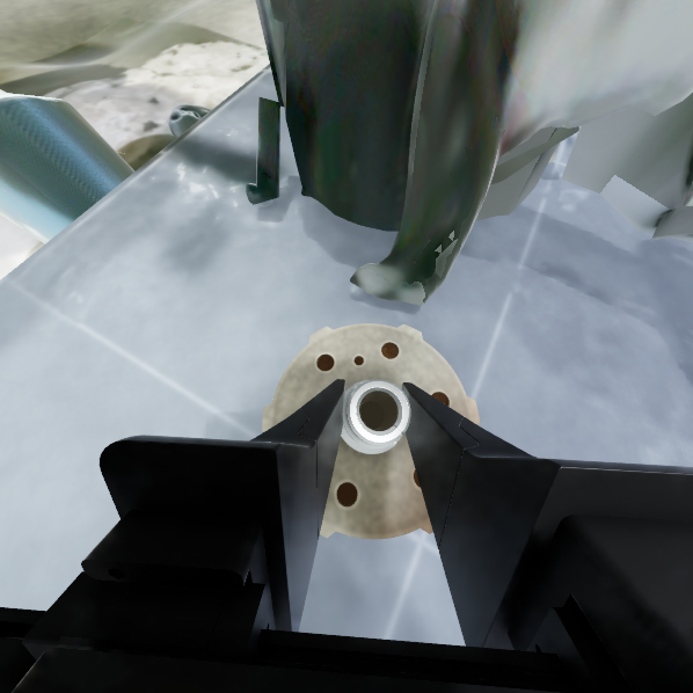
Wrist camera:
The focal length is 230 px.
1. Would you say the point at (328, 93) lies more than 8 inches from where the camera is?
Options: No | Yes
No
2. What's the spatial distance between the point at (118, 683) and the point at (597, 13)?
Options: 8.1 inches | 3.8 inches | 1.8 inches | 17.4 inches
8.1 inches
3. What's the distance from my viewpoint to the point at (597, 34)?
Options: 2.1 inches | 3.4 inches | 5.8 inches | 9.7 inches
3.4 inches
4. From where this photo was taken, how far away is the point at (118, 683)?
0.9 inches
